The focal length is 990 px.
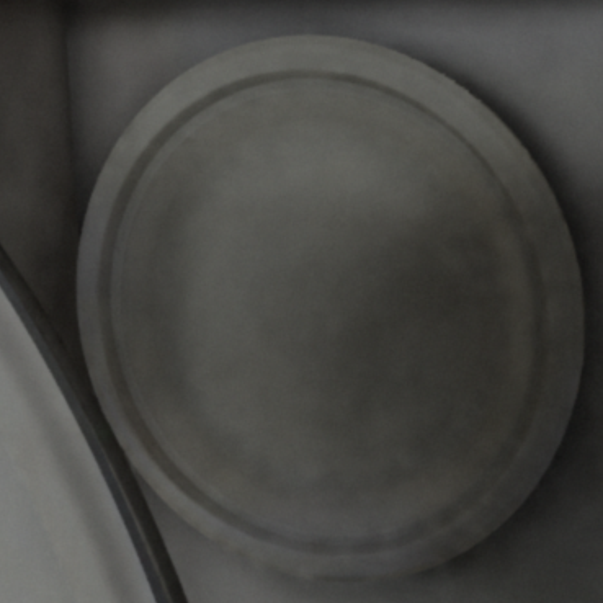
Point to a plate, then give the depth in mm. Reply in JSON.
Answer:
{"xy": [250, 262], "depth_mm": 341}

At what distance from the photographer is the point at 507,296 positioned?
0.302 meters

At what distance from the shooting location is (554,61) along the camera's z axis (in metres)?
0.291

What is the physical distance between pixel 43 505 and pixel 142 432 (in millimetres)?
276

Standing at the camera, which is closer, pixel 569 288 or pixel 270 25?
pixel 569 288

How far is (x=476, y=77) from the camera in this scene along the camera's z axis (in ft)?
0.986

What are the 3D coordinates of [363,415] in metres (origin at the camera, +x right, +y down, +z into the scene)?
(0.021, 0.039, 0.333)

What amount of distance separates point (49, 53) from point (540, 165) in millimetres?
172

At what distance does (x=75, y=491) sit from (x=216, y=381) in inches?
10.86

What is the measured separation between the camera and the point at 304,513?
13.44 inches

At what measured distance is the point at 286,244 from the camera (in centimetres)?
33.4

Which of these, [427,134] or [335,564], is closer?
[427,134]

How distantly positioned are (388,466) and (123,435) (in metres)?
0.097

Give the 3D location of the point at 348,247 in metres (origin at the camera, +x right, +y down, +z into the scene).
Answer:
(0.015, -0.017, 0.325)

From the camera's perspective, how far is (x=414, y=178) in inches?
12.29

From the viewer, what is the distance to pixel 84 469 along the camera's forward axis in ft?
0.261

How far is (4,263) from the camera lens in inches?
3.40
